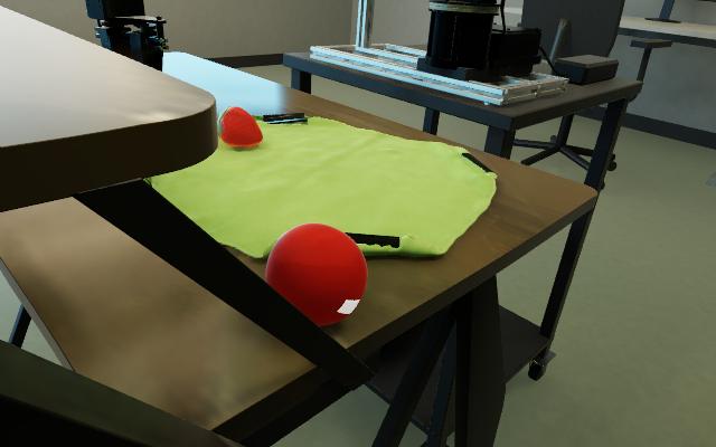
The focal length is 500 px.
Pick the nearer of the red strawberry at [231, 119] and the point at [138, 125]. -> The point at [138, 125]
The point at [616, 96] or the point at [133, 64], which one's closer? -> The point at [133, 64]
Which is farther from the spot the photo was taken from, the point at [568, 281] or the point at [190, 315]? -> The point at [568, 281]
